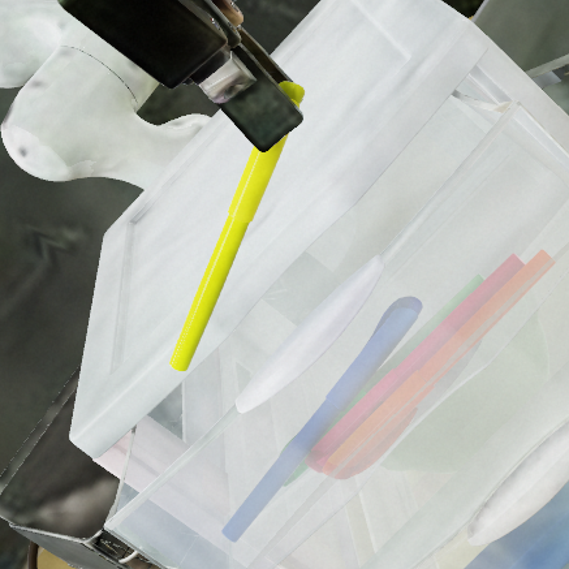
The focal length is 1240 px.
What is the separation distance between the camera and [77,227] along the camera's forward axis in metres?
1.724

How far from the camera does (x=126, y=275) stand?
754mm

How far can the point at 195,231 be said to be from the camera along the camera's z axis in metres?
0.700

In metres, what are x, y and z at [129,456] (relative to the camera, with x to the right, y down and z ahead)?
(-0.069, 0.077, 0.577)

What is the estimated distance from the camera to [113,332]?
0.671 metres

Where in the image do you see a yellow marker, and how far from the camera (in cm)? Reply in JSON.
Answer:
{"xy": [238, 231], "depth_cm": 50.2}

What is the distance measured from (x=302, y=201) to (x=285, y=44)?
0.305 metres

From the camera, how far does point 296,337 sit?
501 millimetres

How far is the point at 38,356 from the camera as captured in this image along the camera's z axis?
168.0cm

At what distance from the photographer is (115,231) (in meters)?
0.866

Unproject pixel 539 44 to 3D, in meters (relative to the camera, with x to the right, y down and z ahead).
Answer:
(0.260, -0.245, 1.244)

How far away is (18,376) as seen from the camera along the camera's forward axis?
5.470ft
